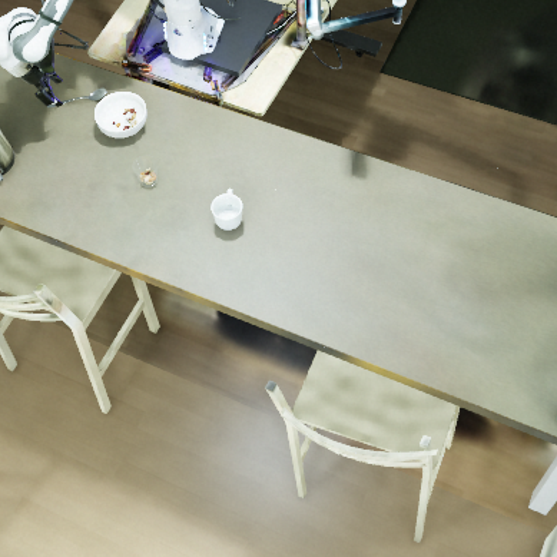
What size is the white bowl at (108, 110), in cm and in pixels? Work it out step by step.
Physical size ≈ 16.4 cm
Edge pixels: (94, 114), (147, 114)
Apparent size = 147 − 94 = 53 px
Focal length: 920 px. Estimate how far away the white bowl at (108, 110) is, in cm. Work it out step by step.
Depth = focal length × physical size / apparent size = 920 × 16.4 / 53 = 284.7 cm
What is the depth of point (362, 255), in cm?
261.4
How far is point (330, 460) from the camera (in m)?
3.219
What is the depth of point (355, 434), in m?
2.630
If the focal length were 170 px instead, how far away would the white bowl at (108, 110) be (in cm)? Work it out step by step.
Depth = focal length × physical size / apparent size = 170 × 16.4 / 53 = 52.6 cm
